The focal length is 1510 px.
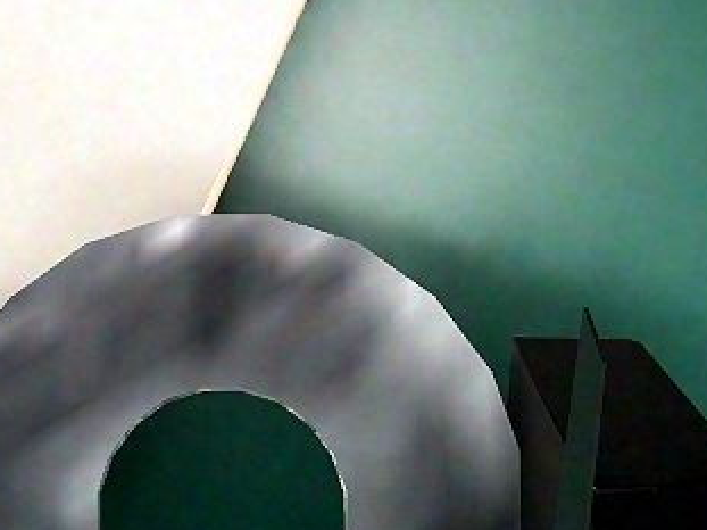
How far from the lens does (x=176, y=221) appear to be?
85 mm

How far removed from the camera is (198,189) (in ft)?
0.459

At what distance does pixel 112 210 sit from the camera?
13.9 cm

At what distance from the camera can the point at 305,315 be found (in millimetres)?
85

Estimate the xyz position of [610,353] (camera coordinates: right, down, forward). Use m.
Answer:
(0.014, 0.005, 0.085)

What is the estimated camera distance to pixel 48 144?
138mm

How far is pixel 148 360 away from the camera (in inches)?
3.30

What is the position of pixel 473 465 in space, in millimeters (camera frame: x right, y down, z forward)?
(7, 11, 84)

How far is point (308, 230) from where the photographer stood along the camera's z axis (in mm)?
86

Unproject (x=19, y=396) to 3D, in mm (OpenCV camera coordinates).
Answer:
(-19, 7, 83)

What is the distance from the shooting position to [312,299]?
85mm

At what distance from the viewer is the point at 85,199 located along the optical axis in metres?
0.139
